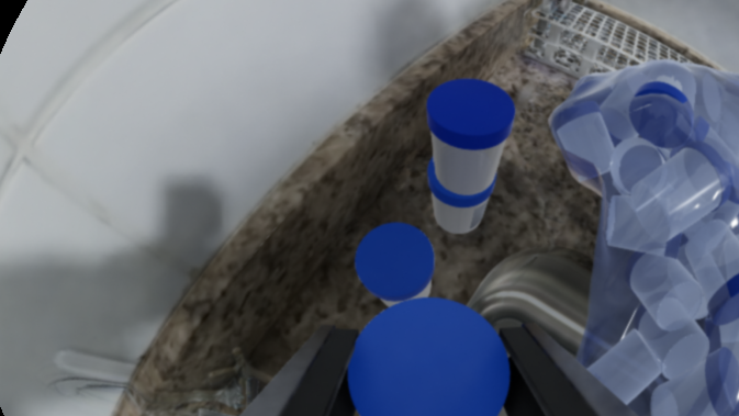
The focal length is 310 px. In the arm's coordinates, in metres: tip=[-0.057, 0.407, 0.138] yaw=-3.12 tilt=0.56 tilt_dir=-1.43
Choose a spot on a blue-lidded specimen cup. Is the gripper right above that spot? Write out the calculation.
Blue-lidded specimen cup: at (460, 175)
Where the gripper would land: (431, 361)
Error right in the picture ≈ 0.017 m
Error up in the picture ≈ 0.097 m
Picture right, in the arm's axes = (cos(yaw), sin(yaw)) = (cos(-3.12), sin(-3.12)) = (-1.000, -0.022)
Picture up, in the arm's axes = (-sin(yaw), cos(yaw)) = (0.022, -1.000)
Move = error right · picture right + error up · picture up = 0.017 · (-1.000, -0.022) + 0.097 · (0.022, -1.000) = (-0.015, -0.097) m
Target = tip + move = (-0.057, 0.407) + (-0.015, -0.097) = (-0.072, 0.310) m
Distance to move = √((-0.015)² + (-0.097)²) = 0.098 m
Lined up (within 0.02 m)? 0.098 ≥ 0.02, so no
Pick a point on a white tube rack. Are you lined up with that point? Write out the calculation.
White tube rack: at (555, 47)
Where the gripper would land: (431, 361)
Error right in the picture ≈ 0.161 m
Error up in the picture ≈ 0.335 m
Picture right, in the arm's axes = (cos(yaw), sin(yaw)) = (cos(-3.12), sin(-3.12)) = (-1.000, -0.022)
Picture up, in the arm's axes = (-sin(yaw), cos(yaw)) = (0.022, -1.000)
Move = error right · picture right + error up · picture up = 0.161 · (-1.000, -0.022) + 0.335 · (0.022, -1.000) = (-0.154, -0.339) m
Target = tip + move = (-0.057, 0.407) + (-0.154, -0.339) = (-0.211, 0.068) m
Distance to move = √((-0.154)² + (-0.339)²) = 0.372 m
Lined up (within 0.02 m)? 0.372 ≥ 0.02, so no
